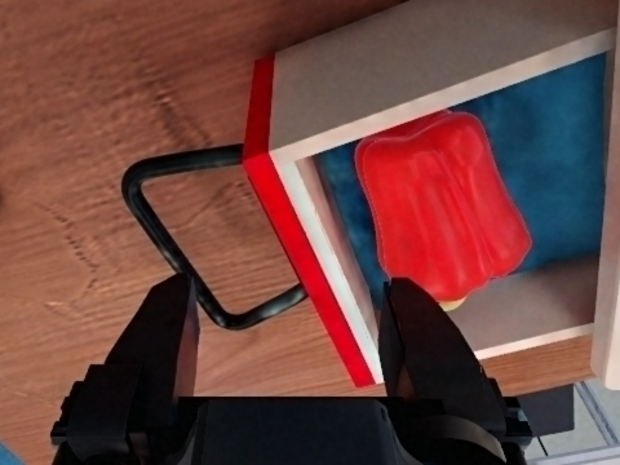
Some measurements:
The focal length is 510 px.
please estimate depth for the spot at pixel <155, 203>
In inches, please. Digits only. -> 10.0
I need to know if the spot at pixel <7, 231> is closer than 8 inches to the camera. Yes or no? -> No
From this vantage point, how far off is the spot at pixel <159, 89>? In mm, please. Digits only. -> 219
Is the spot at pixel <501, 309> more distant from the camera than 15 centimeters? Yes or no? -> Yes
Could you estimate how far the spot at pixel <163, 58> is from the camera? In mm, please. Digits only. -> 211
